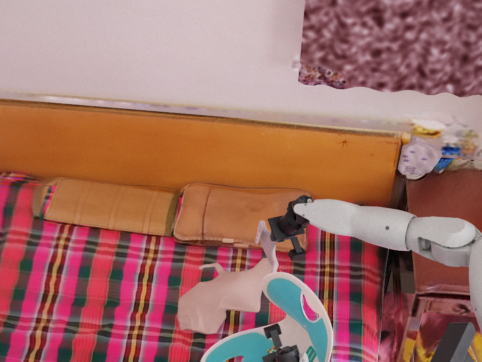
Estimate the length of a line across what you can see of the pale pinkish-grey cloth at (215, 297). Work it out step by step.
Physical span ≈ 26.1 cm
Edge pixels: (178, 302), (261, 293)
Apparent span = √((261 - 178)² + (302 - 293)²) = 83 px
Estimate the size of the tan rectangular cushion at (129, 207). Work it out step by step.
Physical span ≈ 43.0 cm
Edge pixels: (51, 198), (177, 214)
Apparent span = √((177 - 51)² + (214 - 198)²) = 127 px
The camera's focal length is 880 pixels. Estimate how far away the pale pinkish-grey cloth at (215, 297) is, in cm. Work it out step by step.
Depth = focal length × physical span / apparent span = 880 × 26.1 / 83 = 276.7 cm
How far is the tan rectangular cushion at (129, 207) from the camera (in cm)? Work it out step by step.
Depth = focal length × physical span / apparent span = 880 × 43.0 / 127 = 298.0 cm
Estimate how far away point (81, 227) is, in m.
2.925
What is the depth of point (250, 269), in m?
2.809
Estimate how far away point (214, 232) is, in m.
2.859
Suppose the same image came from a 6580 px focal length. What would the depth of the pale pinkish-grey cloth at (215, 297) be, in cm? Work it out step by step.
Depth = focal length × physical span / apparent span = 6580 × 26.1 / 83 = 2069.1 cm
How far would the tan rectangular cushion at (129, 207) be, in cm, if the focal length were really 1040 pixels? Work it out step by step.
Depth = focal length × physical span / apparent span = 1040 × 43.0 / 127 = 352.1 cm
